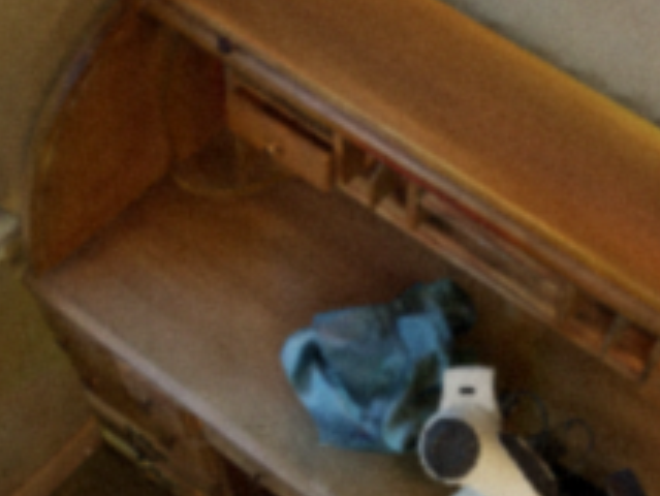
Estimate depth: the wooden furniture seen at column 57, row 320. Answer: 5.9 feet
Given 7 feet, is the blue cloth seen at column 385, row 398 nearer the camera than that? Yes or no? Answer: yes
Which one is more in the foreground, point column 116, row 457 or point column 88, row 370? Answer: point column 88, row 370
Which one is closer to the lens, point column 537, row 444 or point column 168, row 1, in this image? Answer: point column 537, row 444
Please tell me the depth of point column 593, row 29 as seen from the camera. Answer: 4.6 feet
